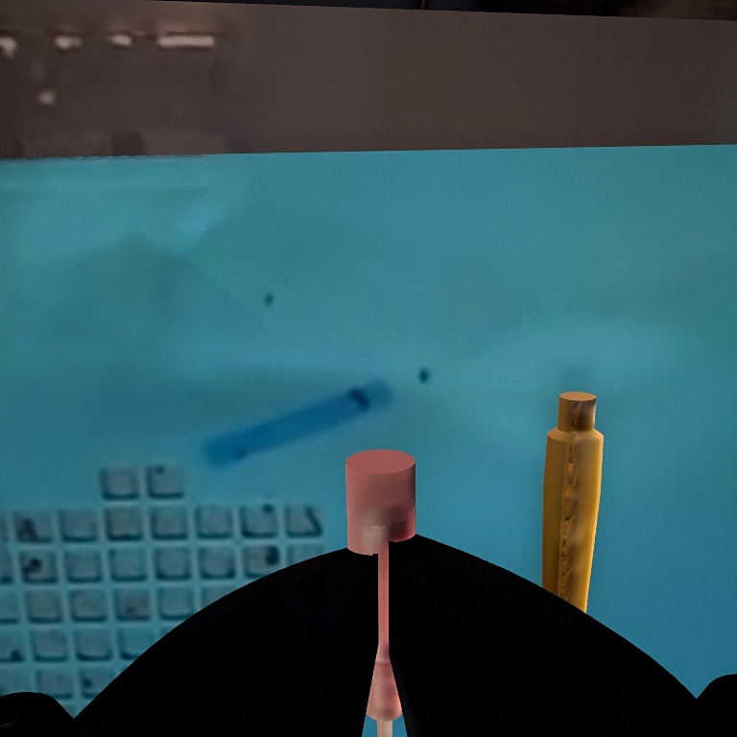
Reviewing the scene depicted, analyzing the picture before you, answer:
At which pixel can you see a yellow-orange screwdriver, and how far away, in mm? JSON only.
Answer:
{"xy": [560, 574], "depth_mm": 135}

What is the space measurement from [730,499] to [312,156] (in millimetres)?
94

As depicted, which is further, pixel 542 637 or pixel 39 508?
pixel 39 508

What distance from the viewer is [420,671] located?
0.085 m

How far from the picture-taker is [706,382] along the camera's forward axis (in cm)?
13.4

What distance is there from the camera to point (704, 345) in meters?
0.132

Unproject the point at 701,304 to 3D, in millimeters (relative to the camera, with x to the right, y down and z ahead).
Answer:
(56, -11, 131)

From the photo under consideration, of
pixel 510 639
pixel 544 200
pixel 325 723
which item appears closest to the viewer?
pixel 325 723

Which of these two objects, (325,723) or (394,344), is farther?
(394,344)

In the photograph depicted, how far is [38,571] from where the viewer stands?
14.1 centimetres

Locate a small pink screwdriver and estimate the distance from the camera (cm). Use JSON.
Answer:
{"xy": [367, 502], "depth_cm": 10.8}

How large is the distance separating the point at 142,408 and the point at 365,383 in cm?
3.8

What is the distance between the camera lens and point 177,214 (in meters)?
0.126

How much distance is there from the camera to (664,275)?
5.10 inches

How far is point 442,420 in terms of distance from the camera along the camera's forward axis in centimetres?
13.5

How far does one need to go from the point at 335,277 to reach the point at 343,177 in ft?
0.053

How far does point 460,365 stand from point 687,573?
0.189 ft

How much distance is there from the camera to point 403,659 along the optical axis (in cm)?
10.0

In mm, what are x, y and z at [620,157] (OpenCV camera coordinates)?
(40, -34, 125)
